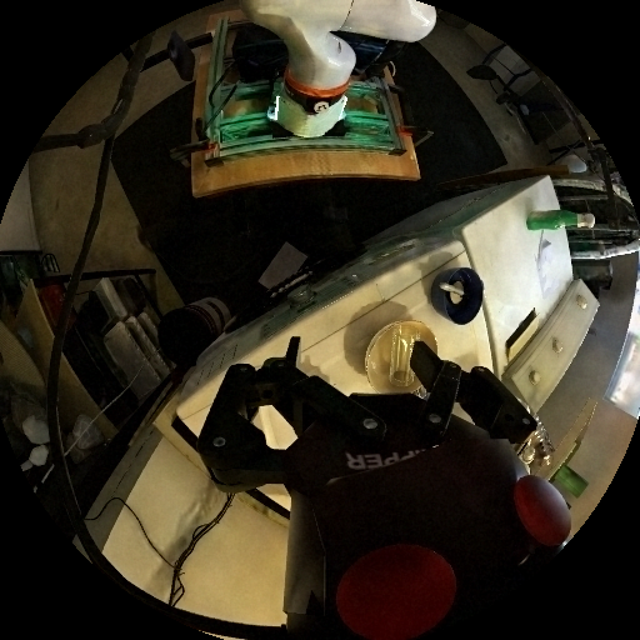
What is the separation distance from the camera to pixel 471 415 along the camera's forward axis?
0.350 feet

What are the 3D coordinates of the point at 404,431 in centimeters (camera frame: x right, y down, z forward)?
(3.1, 4.1, 7.4)

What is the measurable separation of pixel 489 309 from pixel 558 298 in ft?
1.82

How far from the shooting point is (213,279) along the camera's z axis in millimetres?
1281

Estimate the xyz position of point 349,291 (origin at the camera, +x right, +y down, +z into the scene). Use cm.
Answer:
(4.9, -4.7, 37.8)

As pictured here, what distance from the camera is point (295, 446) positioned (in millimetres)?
68

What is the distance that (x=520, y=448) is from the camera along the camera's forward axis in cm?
6.4

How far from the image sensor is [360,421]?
0.234ft

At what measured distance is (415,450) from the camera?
0.213 ft

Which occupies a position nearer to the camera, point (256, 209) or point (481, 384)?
point (481, 384)

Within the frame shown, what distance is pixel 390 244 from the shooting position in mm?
559

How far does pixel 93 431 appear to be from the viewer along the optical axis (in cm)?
38.5

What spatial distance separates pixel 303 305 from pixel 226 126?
47.1 centimetres

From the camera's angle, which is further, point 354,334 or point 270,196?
point 270,196

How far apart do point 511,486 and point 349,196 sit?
151.3cm

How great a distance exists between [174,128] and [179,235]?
854 mm

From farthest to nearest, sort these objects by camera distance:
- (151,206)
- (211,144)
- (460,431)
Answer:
(151,206)
(211,144)
(460,431)
